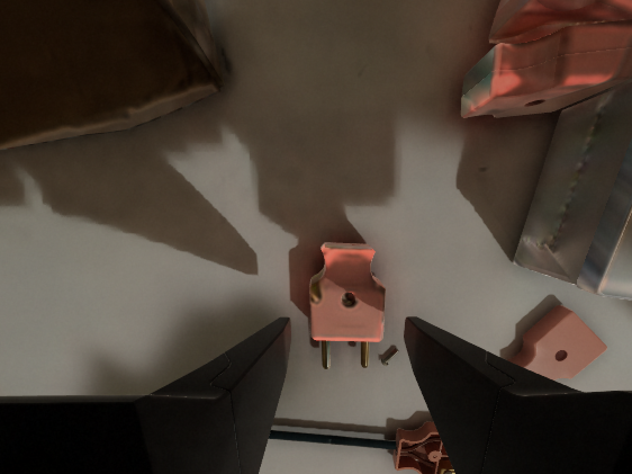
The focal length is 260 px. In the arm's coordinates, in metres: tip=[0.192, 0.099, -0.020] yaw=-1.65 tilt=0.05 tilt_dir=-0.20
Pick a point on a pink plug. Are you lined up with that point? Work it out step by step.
Pink plug: pixel (335, 288)
Spot straight below the gripper: (346, 319)
Error right in the image: about -0.005 m
Error up in the image: about 0.014 m
Image right, in the arm's axes = (cos(yaw), sin(yaw)) = (cos(-1.65), sin(-1.65)) = (-0.079, -0.997)
Image up, in the arm's axes = (-sin(yaw), cos(yaw)) = (0.997, -0.079)
Move = error right * image right + error up * image up = -0.005 * (-0.079, -0.997) + 0.014 * (0.997, -0.079) = (0.014, 0.004) m
New position = tip + move = (0.192, 0.099) + (0.014, 0.004) = (0.206, 0.103) m
Length of the move = sqrt(0.014^2 + 0.004^2) = 0.015 m
Lined up (within 0.02 m)? 0.015 < 0.02, so yes
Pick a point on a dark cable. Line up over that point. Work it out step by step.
Dark cable: pixel (351, 441)
Spot straight below the gripper: (346, 319)
Error right in the image: about 0.004 m
Error up in the image: about -0.076 m
Image right, in the arm's axes = (cos(yaw), sin(yaw)) = (cos(-1.65), sin(-1.65)) = (-0.079, -0.997)
Image up, in the arm's axes = (-sin(yaw), cos(yaw)) = (0.997, -0.079)
Move = error right * image right + error up * image up = 0.004 * (-0.079, -0.997) + (-0.076) * (0.997, -0.079) = (-0.076, 0.002) m
New position = tip + move = (0.192, 0.099) + (-0.076, 0.002) = (0.116, 0.101) m
Length of the move = sqrt((-0.076)^2 + 0.002^2) = 0.076 m
Lined up before the move (within 0.02 m)? 0.076 >= 0.02, so no
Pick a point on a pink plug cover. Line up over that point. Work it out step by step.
Pink plug cover: pixel (571, 341)
Spot straight below the gripper: (346, 319)
Error right in the image: about 0.111 m
Error up in the image: about -0.016 m
Image right, in the arm's axes = (cos(yaw), sin(yaw)) = (cos(-1.65), sin(-1.65)) = (-0.079, -0.997)
Image up, in the arm's axes = (-sin(yaw), cos(yaw)) = (0.997, -0.079)
Move = error right * image right + error up * image up = 0.111 * (-0.079, -0.997) + (-0.016) * (0.997, -0.079) = (-0.025, -0.109) m
New position = tip + move = (0.192, 0.099) + (-0.025, -0.109) = (0.167, -0.010) m
Length of the move = sqrt((-0.025)^2 + (-0.109)^2) = 0.112 m
Lined up before the move (within 0.02 m)? 0.112 >= 0.02, so no
